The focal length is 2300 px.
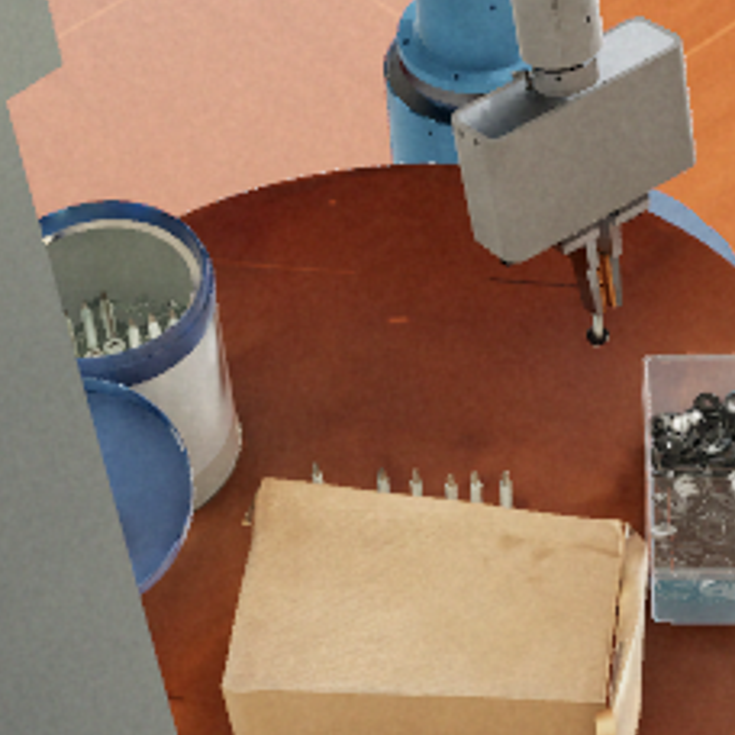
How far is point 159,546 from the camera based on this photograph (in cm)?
128.8

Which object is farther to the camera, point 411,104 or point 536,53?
point 411,104

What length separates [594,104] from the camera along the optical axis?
130.7cm

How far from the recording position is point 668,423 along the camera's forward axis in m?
1.414

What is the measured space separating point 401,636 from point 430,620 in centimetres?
1.8

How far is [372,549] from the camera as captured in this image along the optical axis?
126.8cm

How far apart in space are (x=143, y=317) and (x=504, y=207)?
262mm

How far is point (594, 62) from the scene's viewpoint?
130.3 cm

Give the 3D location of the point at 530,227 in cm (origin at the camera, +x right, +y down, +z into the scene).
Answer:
(9.2, -7.9, 132.2)

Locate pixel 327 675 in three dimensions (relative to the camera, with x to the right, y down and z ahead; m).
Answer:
(-0.021, 0.163, 1.214)

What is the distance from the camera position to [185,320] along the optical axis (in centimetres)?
132.4

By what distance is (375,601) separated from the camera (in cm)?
124.4

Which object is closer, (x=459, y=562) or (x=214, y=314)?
(x=459, y=562)

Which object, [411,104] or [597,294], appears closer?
[597,294]

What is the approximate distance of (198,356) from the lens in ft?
4.430

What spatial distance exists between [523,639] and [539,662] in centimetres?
1.7

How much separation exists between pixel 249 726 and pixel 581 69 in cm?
40.7
